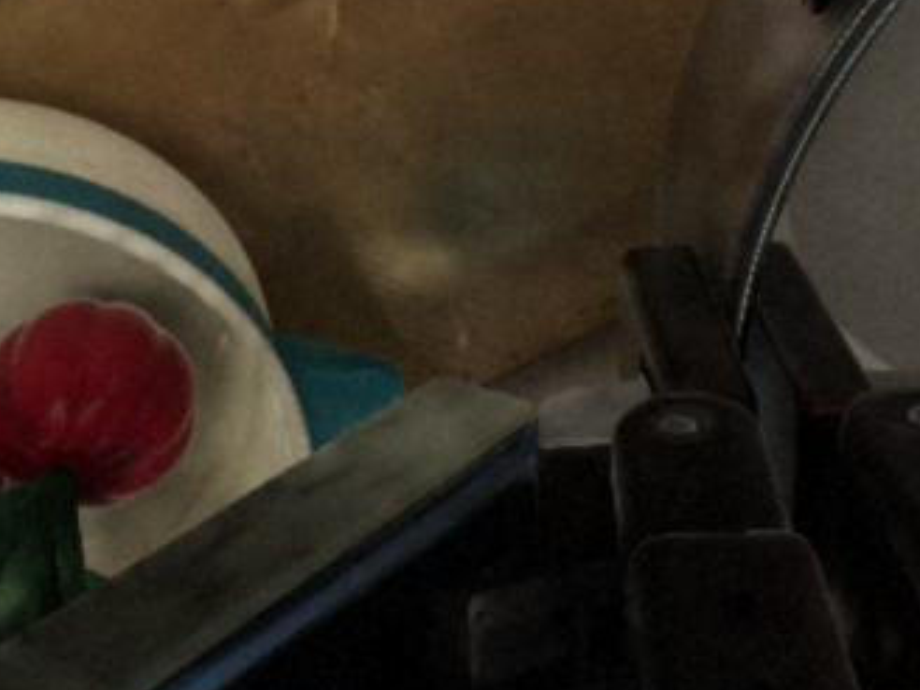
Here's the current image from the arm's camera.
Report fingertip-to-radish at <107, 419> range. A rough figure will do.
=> 7 inches away.
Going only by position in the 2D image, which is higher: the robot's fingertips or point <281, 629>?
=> The robot's fingertips are higher in the 2D image.
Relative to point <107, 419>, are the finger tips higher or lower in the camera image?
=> The finger tips are higher in the camera image.
